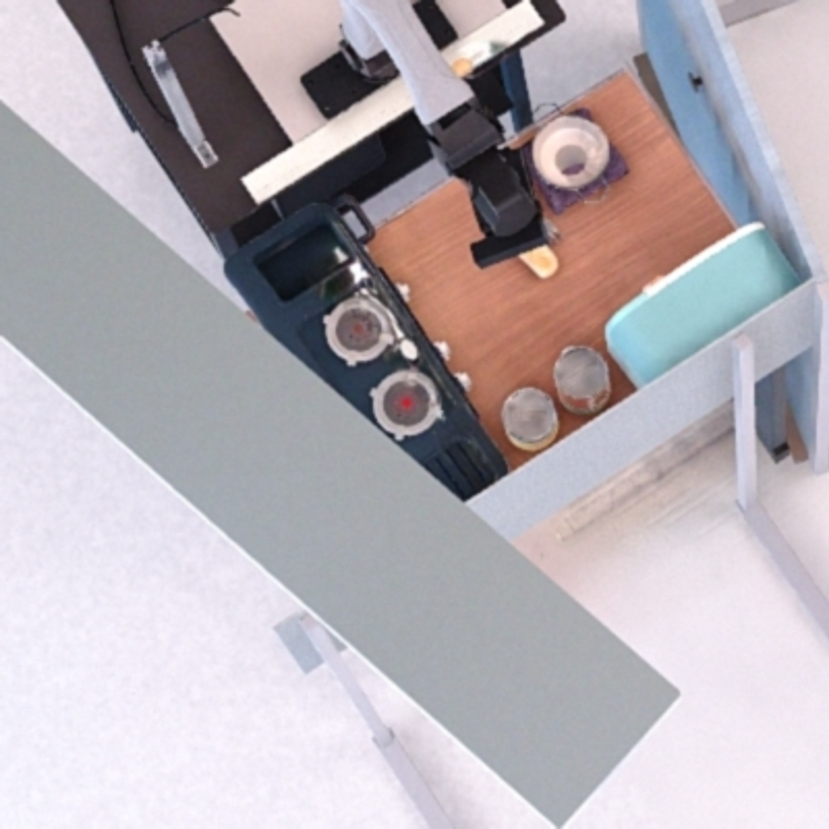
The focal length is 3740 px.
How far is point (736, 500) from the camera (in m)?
5.31
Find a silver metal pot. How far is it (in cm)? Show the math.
Position in the image: (548, 148)
Endpoints: (530, 153), (608, 153)
Size in the image = 608 − 530 = 78 px
True size ≈ 9.8 cm
Distance = focal length × true size / size in the image = 3740 × 9.8 / 78 = 469.9 cm
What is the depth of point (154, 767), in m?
5.26
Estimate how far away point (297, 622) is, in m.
4.40
